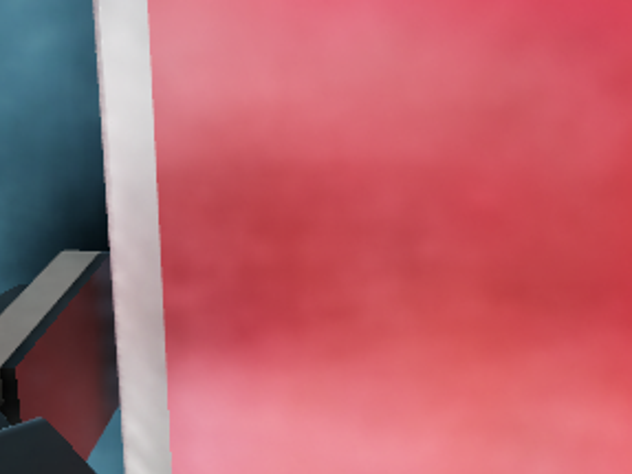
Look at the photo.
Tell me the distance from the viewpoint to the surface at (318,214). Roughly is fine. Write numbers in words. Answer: Five inches
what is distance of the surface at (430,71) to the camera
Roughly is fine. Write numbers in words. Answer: Five inches
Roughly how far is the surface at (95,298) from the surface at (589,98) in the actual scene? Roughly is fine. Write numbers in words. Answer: Three inches
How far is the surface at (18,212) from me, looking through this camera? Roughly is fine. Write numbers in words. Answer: Six inches
